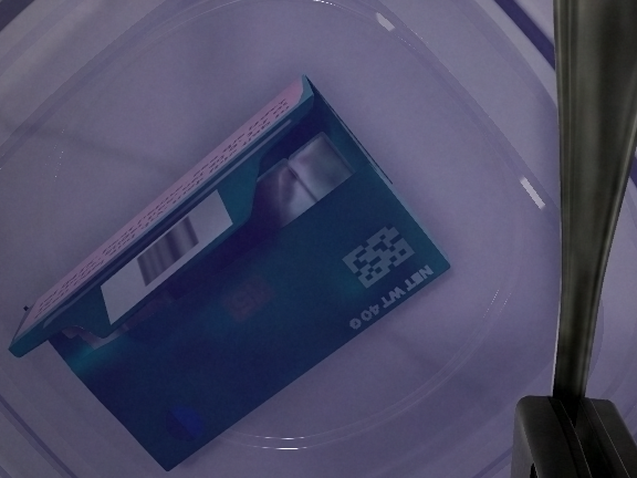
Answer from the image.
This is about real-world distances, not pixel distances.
Prompt: Kindly provide the distance between point column 532, row 427 and point column 605, row 48.
Response: 5.7 centimetres

Prompt: Looking at this photo, what's the depth of point column 605, row 48?
Response: 14.4 centimetres

Prompt: How distant is point column 596, row 83 from point column 563, row 329?
Response: 3.8 centimetres

Prompt: I need the actual distance from point column 575, row 421 to point column 566, row 433, not the on-screen one.
Response: 1.3 centimetres

Prompt: From this vantage point, how far off is point column 575, row 421?
Response: 15.9 centimetres

Prompt: Need depth of point column 596, row 83 from the camera.
Response: 14.6 centimetres

